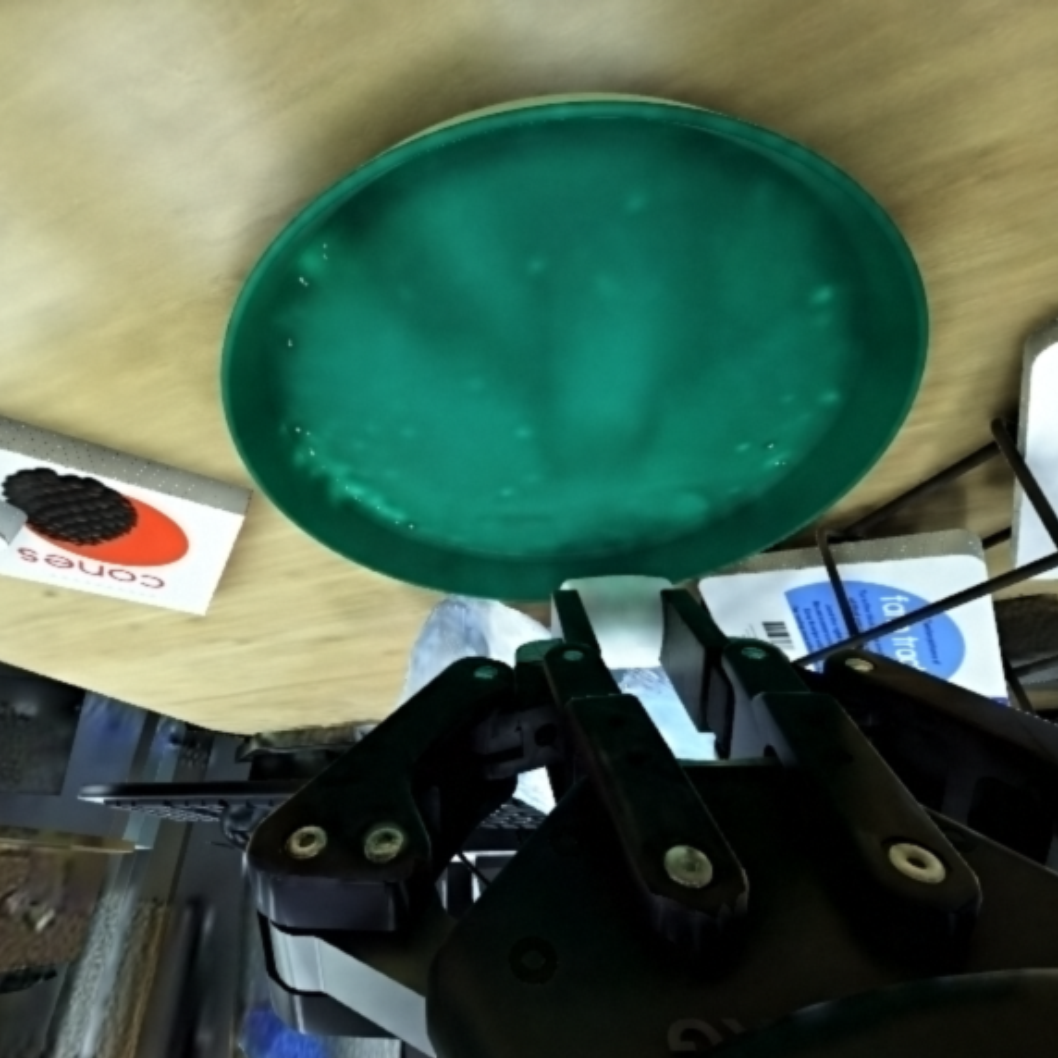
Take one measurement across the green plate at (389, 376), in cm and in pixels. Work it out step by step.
Real size: about 16.9 cm
Opposite edges: (222, 396), (925, 294)
Size in pixels = sqrt((925 - 222)^2 + (396 - 294)^2) = 710 px
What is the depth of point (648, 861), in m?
0.07
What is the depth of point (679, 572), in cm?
23.5
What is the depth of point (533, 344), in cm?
16.0
